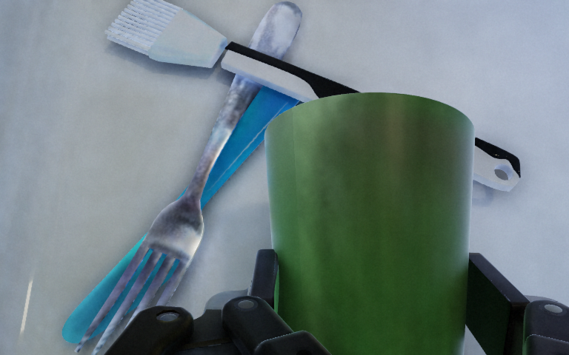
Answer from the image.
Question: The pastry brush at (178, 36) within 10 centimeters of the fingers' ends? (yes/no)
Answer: No

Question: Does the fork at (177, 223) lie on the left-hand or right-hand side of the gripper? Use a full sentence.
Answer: In the photo, the fork at (177, 223) is found to the left of the gripper.

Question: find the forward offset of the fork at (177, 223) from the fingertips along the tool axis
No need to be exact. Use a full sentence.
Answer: The fingertips would come level with the fork at (177, 223) after a forward move of 5 centimeters.

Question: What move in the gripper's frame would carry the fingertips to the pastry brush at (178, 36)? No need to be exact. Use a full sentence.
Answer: The gripper should go 9 centimeters to the left, 9 centimeters up and 11 centimeters forward.

